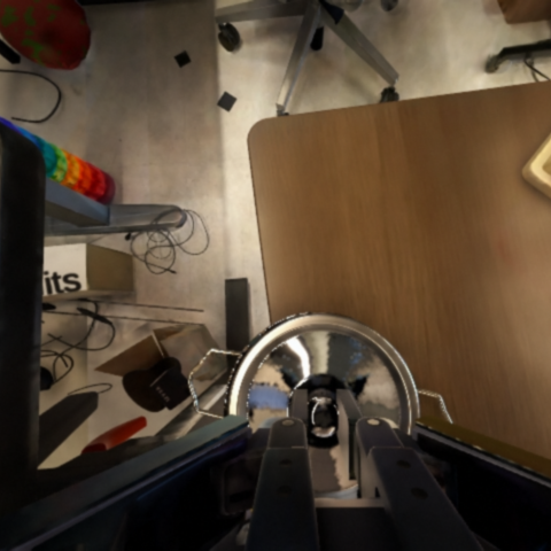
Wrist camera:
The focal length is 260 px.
Distance between end-effector fingertips and the silver pot seen at (x=237, y=354), in centimeters? Number only.
Answer:
5.5
